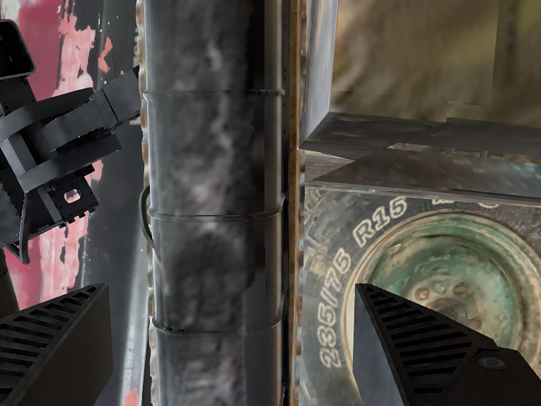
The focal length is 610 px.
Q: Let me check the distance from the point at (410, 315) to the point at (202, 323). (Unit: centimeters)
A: 5.4 centimeters.
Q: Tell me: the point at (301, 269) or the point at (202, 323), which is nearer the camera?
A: The point at (202, 323).
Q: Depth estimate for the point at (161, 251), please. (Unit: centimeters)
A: 16.0 centimeters.
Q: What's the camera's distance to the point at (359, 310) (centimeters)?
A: 16.4 centimeters.
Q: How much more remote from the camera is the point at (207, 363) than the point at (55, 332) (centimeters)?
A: 2.2 centimeters.
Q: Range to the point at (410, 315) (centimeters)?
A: 15.3 centimeters.
